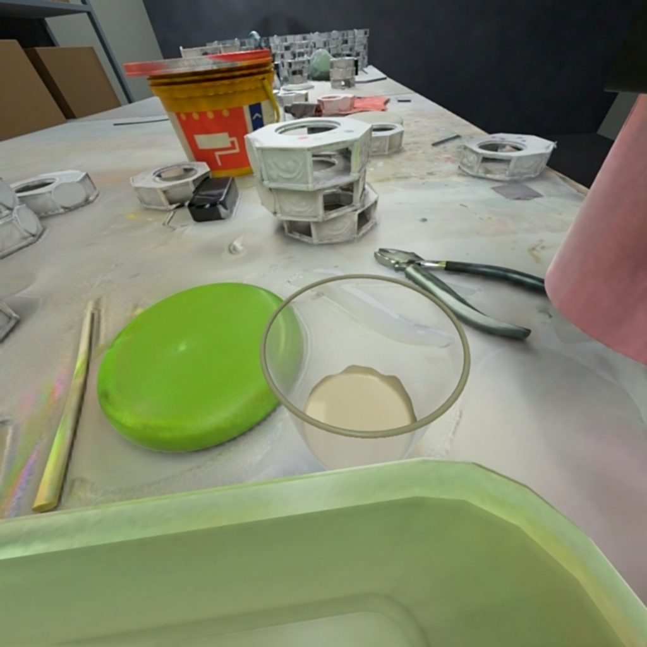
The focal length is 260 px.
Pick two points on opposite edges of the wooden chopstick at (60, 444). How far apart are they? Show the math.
Physical size ≈ 13.0 cm
Edge pixels: (43, 511), (89, 337)
Size in pixels = √((89 − 43)² + (511 − 337)²) = 180 px
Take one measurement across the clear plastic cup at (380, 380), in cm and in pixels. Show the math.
Physical size ≈ 8.3 cm
Edge pixels: (318, 281), (418, 441)
Size in pixels = √((418 − 318)² + (441 − 281)²) = 189 px
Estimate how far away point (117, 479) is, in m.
0.151
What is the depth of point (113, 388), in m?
0.167
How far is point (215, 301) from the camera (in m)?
0.227
